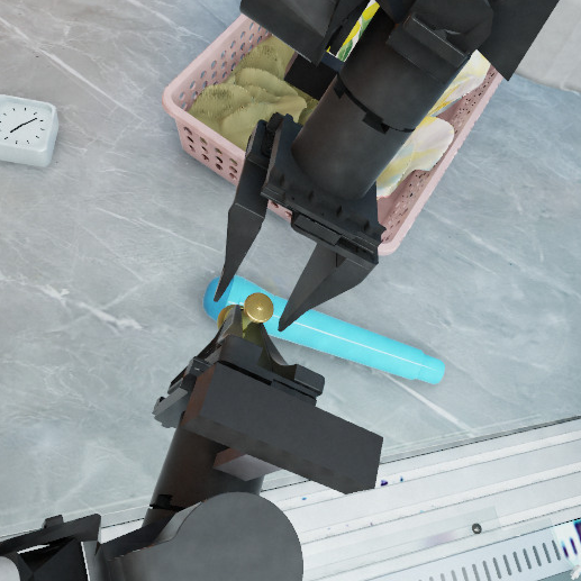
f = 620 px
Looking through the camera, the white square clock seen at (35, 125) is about 597 millimetres away.
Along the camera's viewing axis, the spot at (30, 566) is 278 millimetres out.
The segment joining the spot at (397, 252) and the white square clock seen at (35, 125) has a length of 382 millimetres.
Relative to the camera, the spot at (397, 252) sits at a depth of 666 millimetres.
